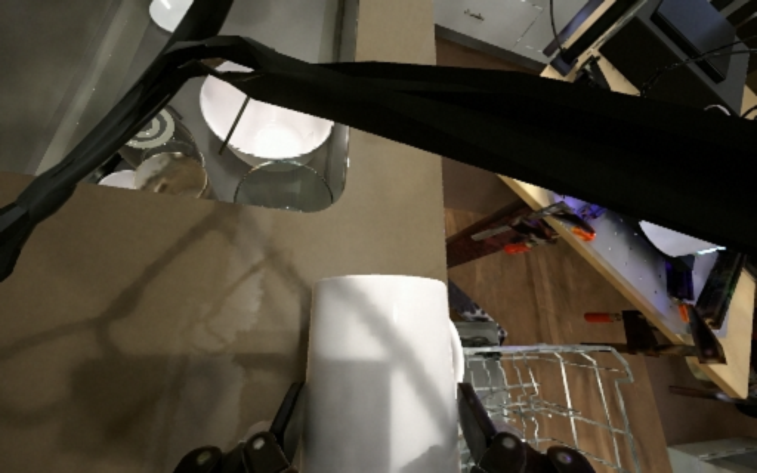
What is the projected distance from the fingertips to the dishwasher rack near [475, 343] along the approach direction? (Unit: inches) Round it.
10 inches
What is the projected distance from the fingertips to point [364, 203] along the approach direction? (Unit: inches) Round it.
3 inches
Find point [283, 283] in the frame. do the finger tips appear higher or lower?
Lower
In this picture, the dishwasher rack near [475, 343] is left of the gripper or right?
Right
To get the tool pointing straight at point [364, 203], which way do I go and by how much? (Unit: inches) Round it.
Left: 1 inch and up: 4 inches
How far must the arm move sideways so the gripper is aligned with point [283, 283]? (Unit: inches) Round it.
Left: 3 inches
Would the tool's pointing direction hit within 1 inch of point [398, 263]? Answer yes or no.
No
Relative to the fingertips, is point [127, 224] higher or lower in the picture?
Higher
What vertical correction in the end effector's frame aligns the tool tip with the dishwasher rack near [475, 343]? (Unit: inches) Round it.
Down: 4 inches
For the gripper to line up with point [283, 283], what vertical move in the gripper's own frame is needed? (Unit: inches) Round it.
Up: 2 inches
